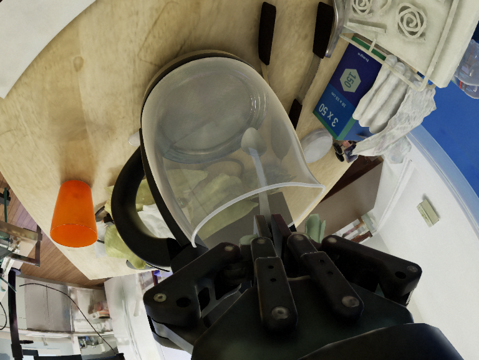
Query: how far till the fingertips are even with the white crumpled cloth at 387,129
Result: 0.100 metres
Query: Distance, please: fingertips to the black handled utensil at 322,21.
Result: 0.249 metres
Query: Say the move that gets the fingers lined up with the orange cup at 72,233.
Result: 0.280 metres left; 0.081 metres down
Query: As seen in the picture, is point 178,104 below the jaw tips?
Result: no
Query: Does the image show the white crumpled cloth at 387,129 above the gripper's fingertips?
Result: yes
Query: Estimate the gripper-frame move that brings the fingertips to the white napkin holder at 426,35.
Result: 0.164 metres right; 0.177 metres up; 0.008 metres forward
